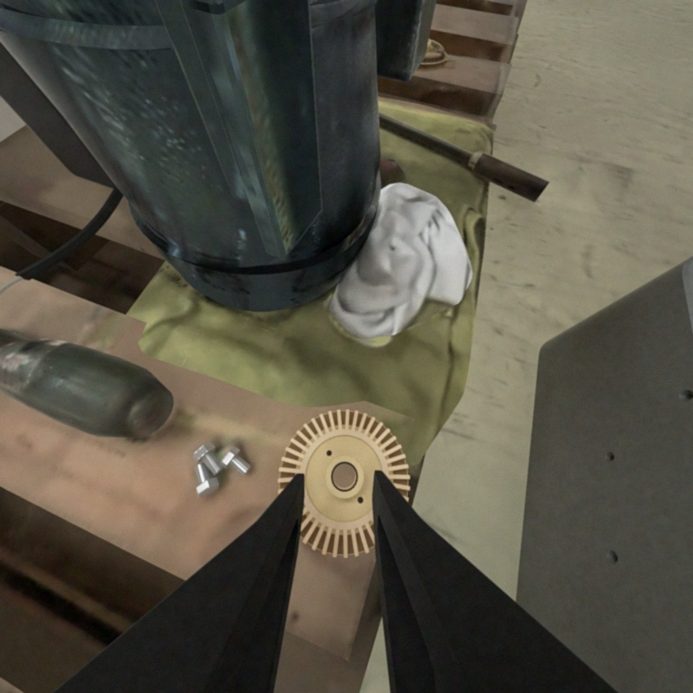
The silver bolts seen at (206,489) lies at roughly 11 centimetres from the camera.
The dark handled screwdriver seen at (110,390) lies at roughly 11 centimetres from the camera.
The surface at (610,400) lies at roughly 26 centimetres from the camera.
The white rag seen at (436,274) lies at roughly 14 centimetres from the camera.
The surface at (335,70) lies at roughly 8 centimetres from the camera.
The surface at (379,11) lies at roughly 10 centimetres from the camera.
